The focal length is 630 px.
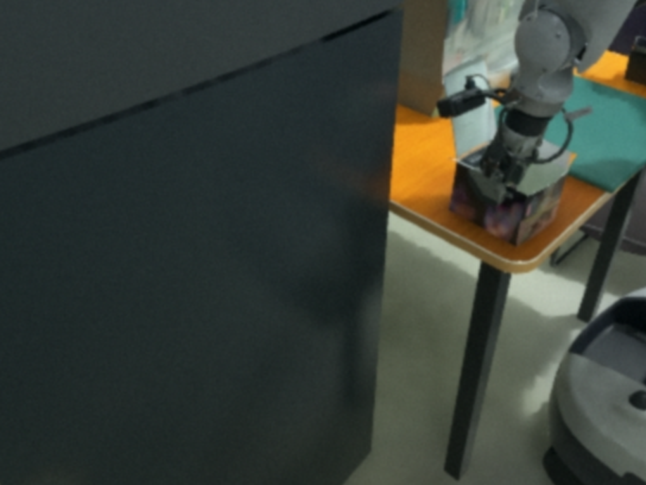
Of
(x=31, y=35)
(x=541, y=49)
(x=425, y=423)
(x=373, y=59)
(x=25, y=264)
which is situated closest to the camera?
(x=31, y=35)

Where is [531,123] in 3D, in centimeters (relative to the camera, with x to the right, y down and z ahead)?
(27.2, -15.5, 80.0)

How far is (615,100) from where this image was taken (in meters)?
1.313

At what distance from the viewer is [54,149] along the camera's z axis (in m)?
0.559

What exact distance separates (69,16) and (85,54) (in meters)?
0.033

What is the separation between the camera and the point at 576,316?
189.7 cm

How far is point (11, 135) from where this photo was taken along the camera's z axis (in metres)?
0.528

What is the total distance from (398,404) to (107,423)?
1.023m

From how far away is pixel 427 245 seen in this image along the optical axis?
218.2 cm

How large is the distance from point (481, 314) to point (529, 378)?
669mm

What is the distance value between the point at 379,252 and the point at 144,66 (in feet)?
1.946

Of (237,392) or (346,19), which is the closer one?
(346,19)

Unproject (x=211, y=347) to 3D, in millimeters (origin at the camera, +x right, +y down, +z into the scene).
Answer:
(-144, 139, 841)

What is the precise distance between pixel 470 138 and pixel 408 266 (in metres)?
1.141

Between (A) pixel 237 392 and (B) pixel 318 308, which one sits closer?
(A) pixel 237 392

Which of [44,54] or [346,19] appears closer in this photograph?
[44,54]

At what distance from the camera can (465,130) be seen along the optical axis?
3.191ft

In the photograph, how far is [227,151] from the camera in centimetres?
69.7

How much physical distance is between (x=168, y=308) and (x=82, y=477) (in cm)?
24.0

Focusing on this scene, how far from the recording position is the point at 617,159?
44.26 inches

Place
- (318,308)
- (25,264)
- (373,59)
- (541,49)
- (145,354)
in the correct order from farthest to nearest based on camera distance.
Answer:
(318,308), (373,59), (145,354), (541,49), (25,264)

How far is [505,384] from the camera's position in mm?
1705

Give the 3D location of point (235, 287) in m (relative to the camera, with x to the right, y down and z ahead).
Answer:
(-0.110, 0.058, 0.818)
